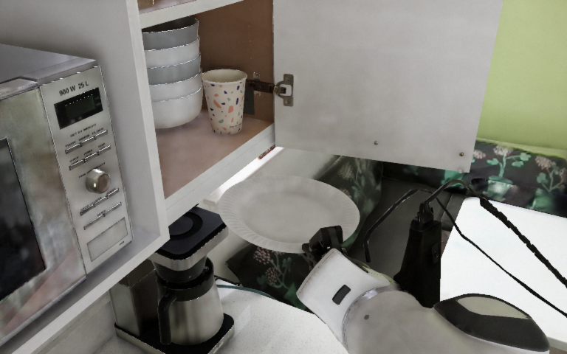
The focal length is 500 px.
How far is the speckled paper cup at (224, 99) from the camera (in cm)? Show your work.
Physical size ≈ 13.3 cm
Edge pixels: (224, 69), (224, 134)
Apparent size = 134 − 69 = 65 px
Depth = focal length × physical size / apparent size = 500 × 13.3 / 65 = 102.3 cm
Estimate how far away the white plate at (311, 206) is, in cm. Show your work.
Physical size ≈ 22.2 cm
Edge pixels: (219, 213), (359, 213)
Apparent size = 359 − 219 = 140 px
Depth = focal length × physical size / apparent size = 500 × 22.2 / 140 = 79.3 cm
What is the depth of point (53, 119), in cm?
54.6
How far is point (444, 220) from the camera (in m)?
2.423
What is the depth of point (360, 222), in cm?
227.1
